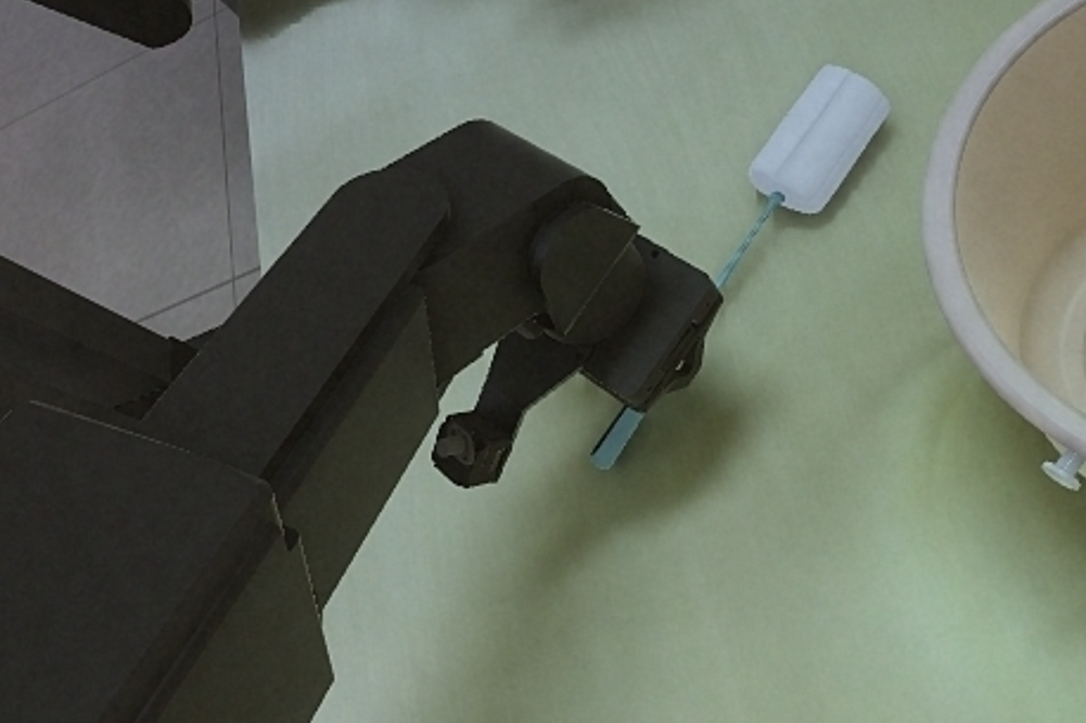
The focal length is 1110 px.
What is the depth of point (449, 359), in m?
0.408
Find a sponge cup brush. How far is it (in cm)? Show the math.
Position in the image: (833, 136)
Edge pixels: (756, 158), (822, 206)
Size in the image = √((822 − 756)² + (206 − 158)²) = 82 px
Actual size ≈ 4.4 cm
Depth = focal length × actual size ÷ size in the image = 1110 × 4.4 ÷ 82 = 59.6 cm
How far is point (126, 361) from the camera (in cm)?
95.6
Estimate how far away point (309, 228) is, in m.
0.382
